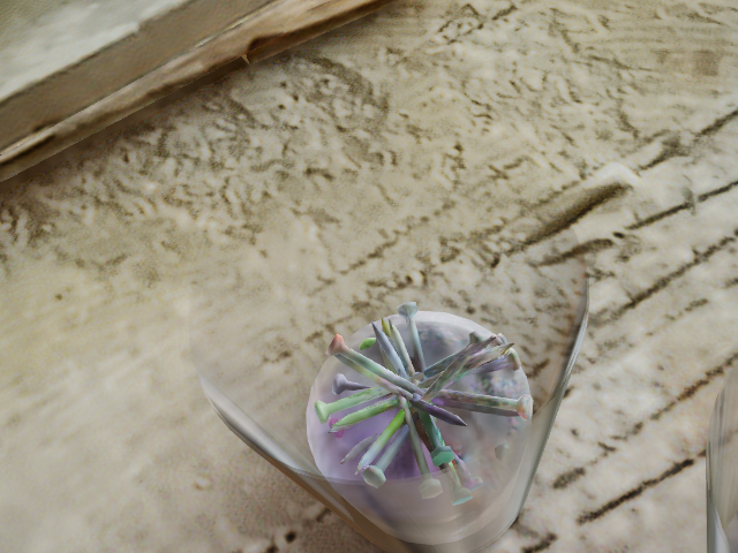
Operator: Can you tell me which is farther away, the clear cup seen at (384, 340) or the spot at pixel (76, 9)?
Robot: the spot at pixel (76, 9)
Operator: Need depth of the spot at pixel (123, 110) from the camera.
Robot: about 28.5 cm
Operator: 46 cm: is the spot at pixel (465, 368) farther than that from the camera? Answer yes or no.
Robot: no
Operator: I'd like to know which is nearer the camera: the spot at pixel (406, 392) or the spot at pixel (96, 42).
Robot: the spot at pixel (406, 392)
Operator: The spot at pixel (242, 52) is how far from the camera?
Robot: about 29.3 cm
Operator: Checking: how far is the spot at pixel (200, 74) from my camera right now?
Robot: about 29.1 cm
